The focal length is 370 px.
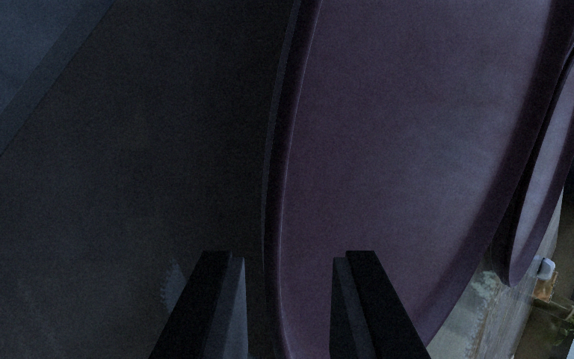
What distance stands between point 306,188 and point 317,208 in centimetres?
1.3

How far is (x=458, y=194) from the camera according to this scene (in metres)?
0.268

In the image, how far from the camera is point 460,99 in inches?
8.05

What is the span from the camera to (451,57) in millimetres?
176

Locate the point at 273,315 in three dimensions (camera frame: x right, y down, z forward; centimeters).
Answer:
(-0.4, 3.9, 10.4)

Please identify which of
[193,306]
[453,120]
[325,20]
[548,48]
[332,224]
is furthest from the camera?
[548,48]

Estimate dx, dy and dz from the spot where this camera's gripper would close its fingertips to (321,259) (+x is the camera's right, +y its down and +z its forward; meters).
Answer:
(0.014, 0.002, 0.060)

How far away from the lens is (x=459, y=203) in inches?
10.91

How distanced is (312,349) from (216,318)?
120 millimetres

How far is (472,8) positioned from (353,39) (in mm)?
100

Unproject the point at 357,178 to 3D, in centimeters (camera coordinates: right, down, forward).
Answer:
(2.8, 0.0, 14.7)

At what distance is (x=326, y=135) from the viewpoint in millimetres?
122

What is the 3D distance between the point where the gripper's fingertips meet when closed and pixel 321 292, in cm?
7.3

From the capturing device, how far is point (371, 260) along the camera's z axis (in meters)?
0.079

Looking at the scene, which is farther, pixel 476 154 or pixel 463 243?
pixel 463 243

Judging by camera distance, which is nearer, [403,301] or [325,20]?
[325,20]

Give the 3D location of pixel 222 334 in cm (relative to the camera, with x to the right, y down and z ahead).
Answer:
(-1.1, 2.5, 5.9)

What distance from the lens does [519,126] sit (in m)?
0.337

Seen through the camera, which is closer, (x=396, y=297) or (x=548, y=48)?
(x=396, y=297)

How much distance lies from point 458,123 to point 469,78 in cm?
2.6

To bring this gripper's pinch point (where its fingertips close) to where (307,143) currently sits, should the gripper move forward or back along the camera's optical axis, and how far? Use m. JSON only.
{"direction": "forward", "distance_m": 0.028}

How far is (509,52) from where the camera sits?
0.245 meters

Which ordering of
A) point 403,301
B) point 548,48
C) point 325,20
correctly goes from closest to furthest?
point 325,20
point 403,301
point 548,48

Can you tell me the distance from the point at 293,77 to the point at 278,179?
0.023 m

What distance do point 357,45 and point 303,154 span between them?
0.039 m

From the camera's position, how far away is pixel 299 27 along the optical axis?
0.076m

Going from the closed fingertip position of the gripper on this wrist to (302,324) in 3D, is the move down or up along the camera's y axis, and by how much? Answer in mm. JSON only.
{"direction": "down", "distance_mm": 31}
